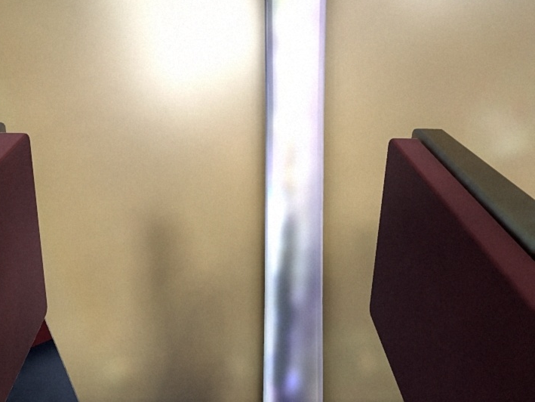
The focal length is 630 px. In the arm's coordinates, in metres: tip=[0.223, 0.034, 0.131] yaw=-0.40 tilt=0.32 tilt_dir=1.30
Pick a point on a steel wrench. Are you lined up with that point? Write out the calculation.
Steel wrench: pixel (301, 308)
Spot straight below the gripper: (229, 185)
Offset right in the image ≈ 0.017 m
Offset up in the image ≈ -0.028 m
Image right, in the arm's axes = (cos(yaw), sin(yaw)) = (cos(-0.40), sin(-0.40)) = (0.921, -0.389)
Image up, in the arm's axes = (-sin(yaw), cos(yaw)) = (0.389, 0.921)
Move = offset right * image right + offset up * image up = 0.017 * (0.921, -0.389) + (-0.028) * (0.389, 0.921) = (0.005, -0.032) m
New position = tip + move = (0.223, 0.034) + (0.005, -0.032) = (0.228, 0.002) m
Length of the move = sqrt(0.005^2 + (-0.032)^2) = 0.032 m
Lined up (within 0.02 m)? 0.032 >= 0.02, so no
